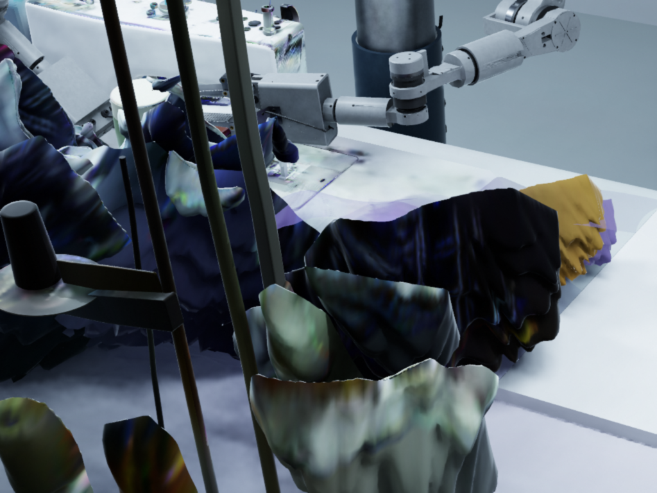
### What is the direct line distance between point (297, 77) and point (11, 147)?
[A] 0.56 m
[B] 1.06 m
[A]

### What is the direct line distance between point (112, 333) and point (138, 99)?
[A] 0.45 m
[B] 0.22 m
[A]

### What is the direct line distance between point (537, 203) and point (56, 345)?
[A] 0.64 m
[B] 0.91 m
[A]

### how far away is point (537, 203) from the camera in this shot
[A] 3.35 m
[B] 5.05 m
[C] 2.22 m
[C]

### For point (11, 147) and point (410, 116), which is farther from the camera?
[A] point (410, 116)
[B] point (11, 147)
[A]

